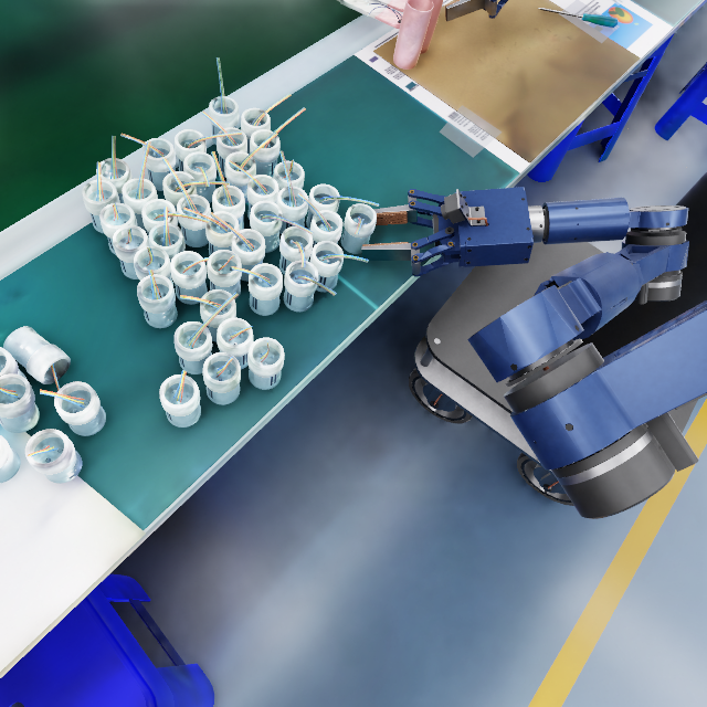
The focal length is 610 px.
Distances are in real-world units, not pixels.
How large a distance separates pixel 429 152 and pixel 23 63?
21.68 inches

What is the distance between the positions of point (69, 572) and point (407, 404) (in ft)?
3.565

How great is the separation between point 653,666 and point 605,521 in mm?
317

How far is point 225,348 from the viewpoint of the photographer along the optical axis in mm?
601

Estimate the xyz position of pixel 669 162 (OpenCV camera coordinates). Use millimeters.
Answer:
(1105, -665, 2131)

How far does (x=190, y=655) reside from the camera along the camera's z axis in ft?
3.996

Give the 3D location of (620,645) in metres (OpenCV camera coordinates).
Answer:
(0.593, 0.650, 1.357)

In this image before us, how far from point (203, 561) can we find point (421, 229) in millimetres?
897

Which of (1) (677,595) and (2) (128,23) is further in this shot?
(1) (677,595)

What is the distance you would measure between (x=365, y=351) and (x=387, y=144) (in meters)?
0.814

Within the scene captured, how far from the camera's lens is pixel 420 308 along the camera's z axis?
1.686 metres

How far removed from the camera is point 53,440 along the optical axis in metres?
0.541

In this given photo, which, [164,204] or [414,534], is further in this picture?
[414,534]

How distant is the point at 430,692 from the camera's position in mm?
1255

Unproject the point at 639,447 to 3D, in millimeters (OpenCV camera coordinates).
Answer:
(191, 63, 409)

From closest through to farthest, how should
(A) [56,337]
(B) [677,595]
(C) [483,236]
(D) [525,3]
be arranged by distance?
(A) [56,337] < (C) [483,236] < (D) [525,3] < (B) [677,595]

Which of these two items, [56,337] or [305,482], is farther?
[305,482]

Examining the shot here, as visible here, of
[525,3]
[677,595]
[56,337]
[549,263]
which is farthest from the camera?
[677,595]

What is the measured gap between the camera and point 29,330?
600 millimetres

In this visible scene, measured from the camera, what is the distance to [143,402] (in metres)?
0.613

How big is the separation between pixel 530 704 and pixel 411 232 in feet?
3.482

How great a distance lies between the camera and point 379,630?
129.4cm

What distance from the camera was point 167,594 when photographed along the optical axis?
4.138ft
